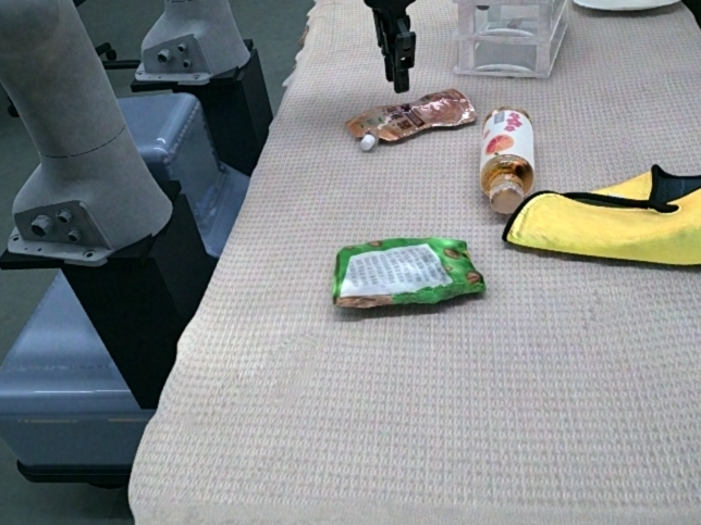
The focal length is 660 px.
Is it pixel 38,129 or the brown pouch at pixel 396,116 that's closer to the camera? Answer in a sentence.
Answer:
It's pixel 38,129.
Estimate how far from the lens the green snack packet at pixel 440,265 is. Answer in a sentence.
Answer:
It's 0.718 m away.
Can you tell how much farther the camera is from pixel 123,207 than from pixel 234,417? Tell me briefly.
Answer:
Estimated 0.194 m.
Find the depth of pixel 38,364. Answer in a sentence.
Answer:
It's about 1.233 m away.
What's the z-distance of pixel 610,94 from the camera? Tell me briefly.
Answer:
Looks like 1.001 m.
How far are pixel 123,207 and pixel 38,458 from each other? Tell me briefly.
Answer:
Close to 0.697 m.
